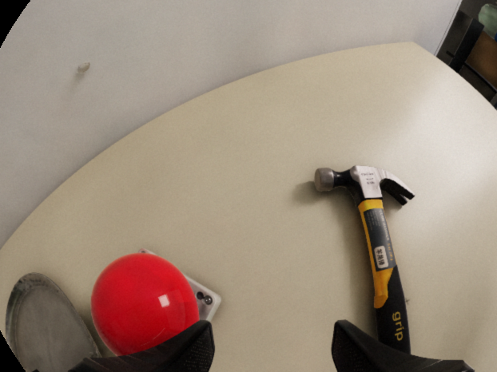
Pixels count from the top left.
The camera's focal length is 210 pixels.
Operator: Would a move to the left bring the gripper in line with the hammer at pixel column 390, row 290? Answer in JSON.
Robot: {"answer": false}
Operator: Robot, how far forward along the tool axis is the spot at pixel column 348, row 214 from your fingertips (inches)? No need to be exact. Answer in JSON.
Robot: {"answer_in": 5}
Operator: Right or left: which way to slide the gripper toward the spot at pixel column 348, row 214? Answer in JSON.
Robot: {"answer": "right"}
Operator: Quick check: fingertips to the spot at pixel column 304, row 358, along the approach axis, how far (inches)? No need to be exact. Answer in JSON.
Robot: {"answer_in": 2}
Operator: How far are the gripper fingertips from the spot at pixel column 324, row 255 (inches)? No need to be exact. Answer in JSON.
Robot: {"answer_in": 4}
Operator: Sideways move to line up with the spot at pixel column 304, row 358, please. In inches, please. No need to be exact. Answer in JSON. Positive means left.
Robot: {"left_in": -1}
